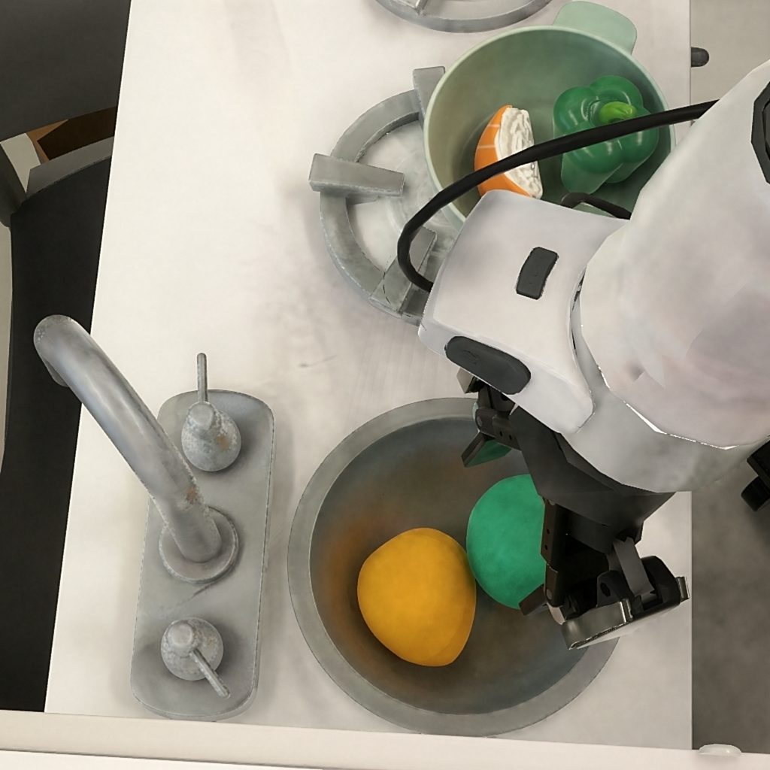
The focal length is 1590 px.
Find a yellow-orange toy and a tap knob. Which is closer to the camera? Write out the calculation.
Yellow-orange toy: at (440, 586), depth ≈ 75.5 cm
Tap knob: at (180, 650), depth ≈ 68.4 cm
Comparison: 68.4 < 75.5
Closer to the camera: tap knob
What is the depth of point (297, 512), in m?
0.768
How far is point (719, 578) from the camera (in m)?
1.674
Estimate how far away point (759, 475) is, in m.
1.638
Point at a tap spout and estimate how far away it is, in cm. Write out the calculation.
Location: (77, 365)
Edges: (116, 448), (156, 418)
Size in the image = √((156 - 116)² + (448 - 418)²) = 50 px
Physical size ≈ 1.9 cm
Depth = focal length · physical size / size in the image = 1590 · 1.9 / 50 = 60.4 cm
